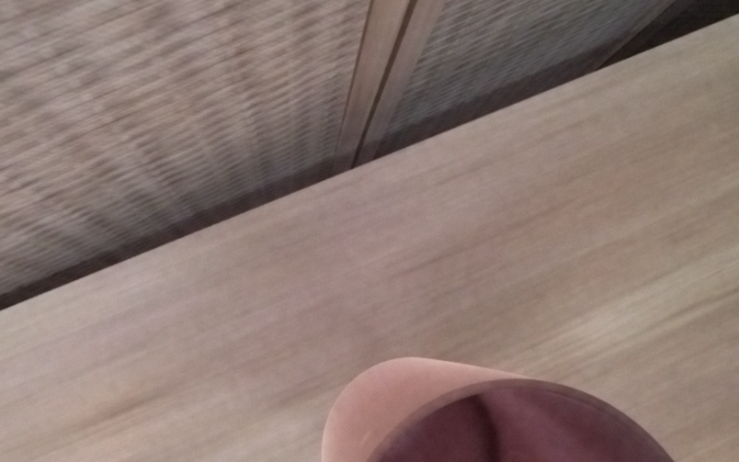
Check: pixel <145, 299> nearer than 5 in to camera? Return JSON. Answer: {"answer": false}
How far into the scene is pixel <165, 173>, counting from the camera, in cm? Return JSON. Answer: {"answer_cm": 27.7}
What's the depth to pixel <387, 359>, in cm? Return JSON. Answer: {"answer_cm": 28.2}
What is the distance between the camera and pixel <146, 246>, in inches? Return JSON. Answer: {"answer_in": 15.0}
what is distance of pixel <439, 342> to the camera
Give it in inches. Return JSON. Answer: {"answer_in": 11.5}
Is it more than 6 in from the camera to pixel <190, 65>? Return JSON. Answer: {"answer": true}
